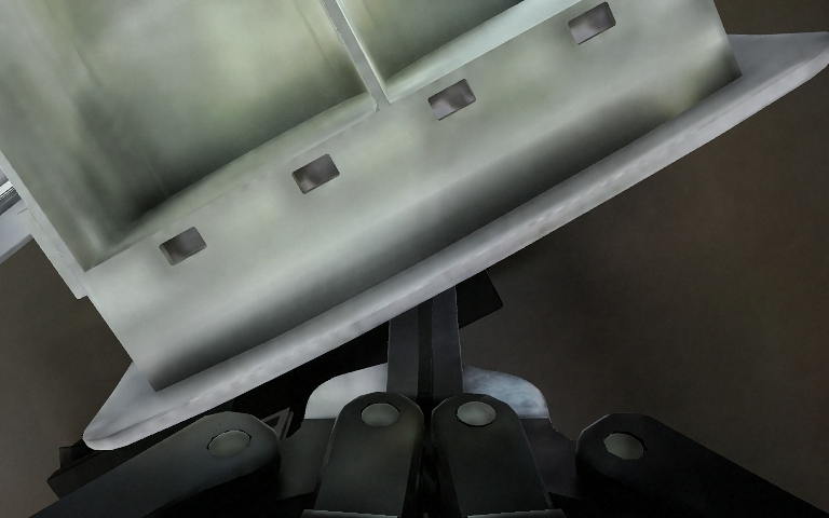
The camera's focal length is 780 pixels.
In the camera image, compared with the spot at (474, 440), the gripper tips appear higher.
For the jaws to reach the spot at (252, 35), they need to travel 4 cm left, 5 cm up and 4 cm forward.
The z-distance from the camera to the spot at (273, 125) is 17 cm.
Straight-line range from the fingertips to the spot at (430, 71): 5 cm.
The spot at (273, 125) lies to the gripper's left.
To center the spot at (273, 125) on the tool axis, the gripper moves 3 cm left and 3 cm up.
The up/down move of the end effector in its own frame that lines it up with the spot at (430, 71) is 5 cm up.
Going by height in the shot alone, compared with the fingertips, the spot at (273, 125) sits higher.
